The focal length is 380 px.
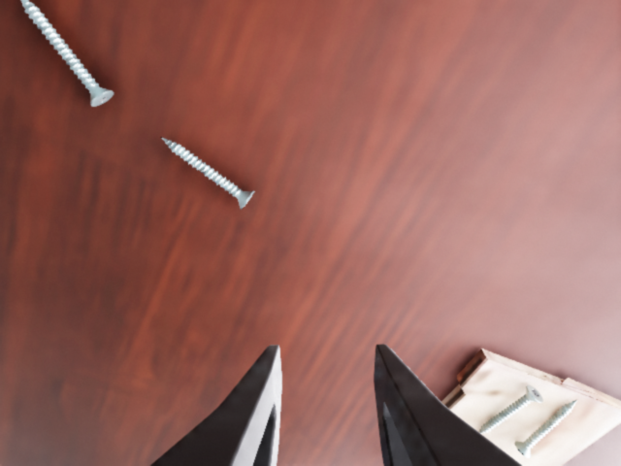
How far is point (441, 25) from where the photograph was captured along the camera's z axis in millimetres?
109

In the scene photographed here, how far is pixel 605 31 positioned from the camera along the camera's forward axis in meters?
0.108

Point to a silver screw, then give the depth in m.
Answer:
(63, 48), 0.110 m

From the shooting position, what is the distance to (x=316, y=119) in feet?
0.397

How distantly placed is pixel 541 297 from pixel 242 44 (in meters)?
0.142

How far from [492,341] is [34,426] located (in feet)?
0.732

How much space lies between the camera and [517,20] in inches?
4.24

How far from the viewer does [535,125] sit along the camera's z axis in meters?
0.120

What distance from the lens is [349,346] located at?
0.530 feet

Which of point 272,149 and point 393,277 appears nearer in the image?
point 272,149

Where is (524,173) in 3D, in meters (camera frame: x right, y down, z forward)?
(0.072, -0.020, 0.127)

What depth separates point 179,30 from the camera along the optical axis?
111mm

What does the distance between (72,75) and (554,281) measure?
182mm

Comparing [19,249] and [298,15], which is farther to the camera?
[19,249]

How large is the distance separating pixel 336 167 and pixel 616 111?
8.8 centimetres

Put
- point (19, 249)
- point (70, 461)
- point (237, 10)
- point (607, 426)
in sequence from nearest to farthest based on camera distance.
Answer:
point (237, 10) < point (19, 249) < point (607, 426) < point (70, 461)

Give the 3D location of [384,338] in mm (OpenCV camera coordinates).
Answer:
(31, 44, 159)

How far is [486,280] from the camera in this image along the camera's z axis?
0.145 m
